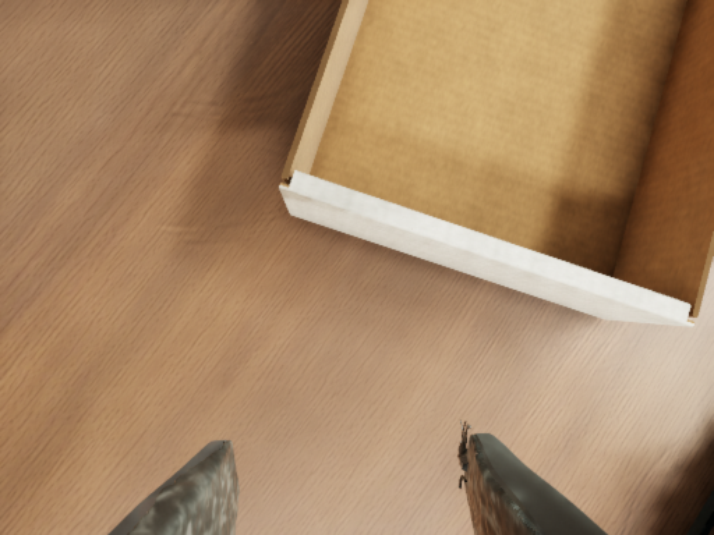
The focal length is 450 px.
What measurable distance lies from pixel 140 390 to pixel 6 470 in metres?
0.07

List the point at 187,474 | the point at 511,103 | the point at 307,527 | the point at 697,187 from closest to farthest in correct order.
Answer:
the point at 187,474 < the point at 697,187 < the point at 307,527 < the point at 511,103

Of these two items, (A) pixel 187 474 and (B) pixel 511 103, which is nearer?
(A) pixel 187 474

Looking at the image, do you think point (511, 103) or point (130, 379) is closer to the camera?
point (130, 379)

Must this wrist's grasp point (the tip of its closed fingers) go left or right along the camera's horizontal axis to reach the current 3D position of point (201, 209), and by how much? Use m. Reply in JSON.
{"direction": "left", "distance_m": 0.077}

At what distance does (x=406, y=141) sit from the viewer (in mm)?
233

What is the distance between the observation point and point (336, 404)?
0.734ft

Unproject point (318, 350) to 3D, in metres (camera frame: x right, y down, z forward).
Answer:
(-0.019, 0.041, 0.225)

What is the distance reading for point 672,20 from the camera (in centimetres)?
24.9

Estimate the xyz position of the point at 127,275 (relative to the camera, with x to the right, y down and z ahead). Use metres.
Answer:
(-0.112, 0.004, 0.221)

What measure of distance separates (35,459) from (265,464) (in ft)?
0.35

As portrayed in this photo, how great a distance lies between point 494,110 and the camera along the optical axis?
23.8 cm

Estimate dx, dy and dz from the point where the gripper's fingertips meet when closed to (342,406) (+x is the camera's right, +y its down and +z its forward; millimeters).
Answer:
(-6, 29, 132)

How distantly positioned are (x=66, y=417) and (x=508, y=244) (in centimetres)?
21.5

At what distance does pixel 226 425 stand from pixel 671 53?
30.6 centimetres

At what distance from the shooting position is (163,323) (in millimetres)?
220

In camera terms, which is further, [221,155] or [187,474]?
[221,155]

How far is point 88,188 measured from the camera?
222mm

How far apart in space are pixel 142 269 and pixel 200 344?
0.05 m

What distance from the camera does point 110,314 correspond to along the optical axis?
8.61 inches

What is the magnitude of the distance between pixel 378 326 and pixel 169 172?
0.427 feet

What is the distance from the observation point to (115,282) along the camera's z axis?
22.0 cm

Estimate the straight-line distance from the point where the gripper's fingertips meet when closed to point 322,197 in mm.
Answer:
104

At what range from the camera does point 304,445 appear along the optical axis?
22.1 cm

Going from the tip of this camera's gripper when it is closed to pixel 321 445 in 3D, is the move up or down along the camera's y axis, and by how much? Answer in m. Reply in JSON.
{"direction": "down", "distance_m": 0.047}

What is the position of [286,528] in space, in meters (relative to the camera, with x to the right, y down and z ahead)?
(-0.034, 0.126, 0.218)

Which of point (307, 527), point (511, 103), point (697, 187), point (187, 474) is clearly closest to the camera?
point (187, 474)
